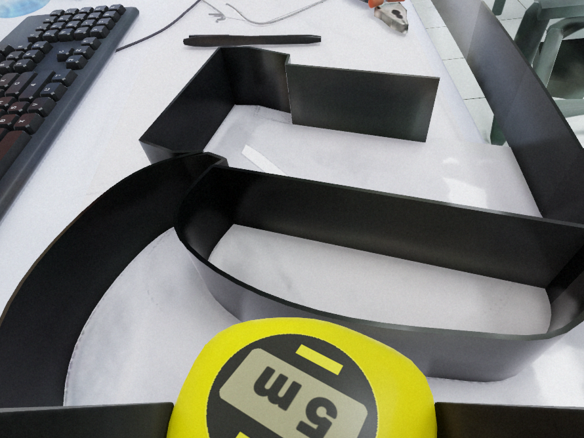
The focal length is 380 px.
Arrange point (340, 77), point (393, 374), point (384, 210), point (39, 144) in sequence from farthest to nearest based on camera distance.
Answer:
1. point (39, 144)
2. point (340, 77)
3. point (384, 210)
4. point (393, 374)

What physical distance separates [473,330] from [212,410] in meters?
0.140

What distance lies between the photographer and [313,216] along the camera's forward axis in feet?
0.667

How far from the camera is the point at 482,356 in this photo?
14.0 centimetres

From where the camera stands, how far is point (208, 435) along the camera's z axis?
0.081 meters

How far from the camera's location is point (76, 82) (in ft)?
1.156

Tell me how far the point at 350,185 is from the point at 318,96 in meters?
0.070

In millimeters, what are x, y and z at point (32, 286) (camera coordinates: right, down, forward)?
(-116, 30, 167)

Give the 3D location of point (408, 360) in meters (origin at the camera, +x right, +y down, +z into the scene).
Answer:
(0.032, 0.039, 0.103)

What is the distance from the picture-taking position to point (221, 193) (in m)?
0.213

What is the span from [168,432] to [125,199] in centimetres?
14.4

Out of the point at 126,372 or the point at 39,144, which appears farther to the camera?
the point at 39,144

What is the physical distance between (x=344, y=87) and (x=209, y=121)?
10.3cm

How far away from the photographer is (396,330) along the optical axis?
0.437 ft

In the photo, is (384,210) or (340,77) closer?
(384,210)

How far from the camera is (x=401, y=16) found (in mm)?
375

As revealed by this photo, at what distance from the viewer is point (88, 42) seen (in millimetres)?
389

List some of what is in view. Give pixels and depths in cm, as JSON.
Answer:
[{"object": "black rod", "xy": [312, 37], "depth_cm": 37.0}]
